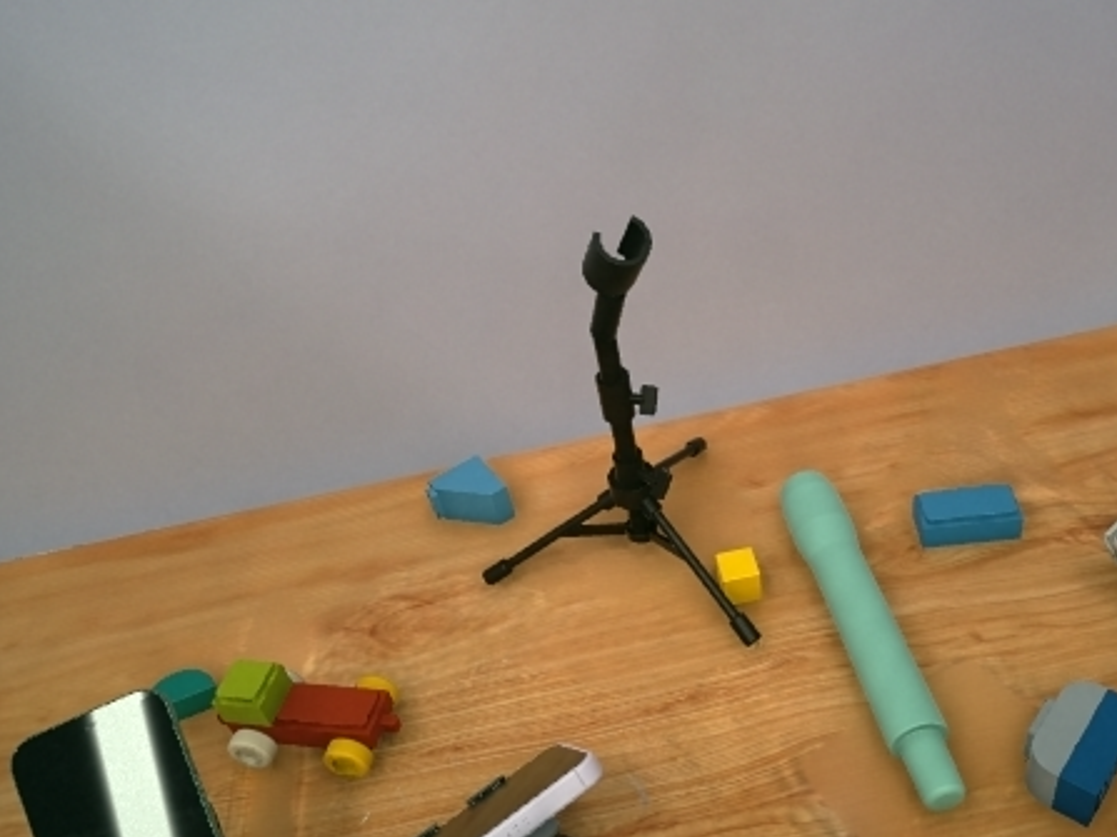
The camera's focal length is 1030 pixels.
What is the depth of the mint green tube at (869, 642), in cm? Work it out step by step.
Real span ~ 3.3 cm
Edges: (847, 653), (899, 629)
Apparent span = sqrt((899 - 847)**2 + (653 - 629)**2) = 57 px
Distance = focal length * real span / apparent span = 1030 * 3.3 / 57 = 59.6 cm
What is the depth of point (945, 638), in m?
0.629
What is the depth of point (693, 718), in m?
0.613
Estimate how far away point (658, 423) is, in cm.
82.0
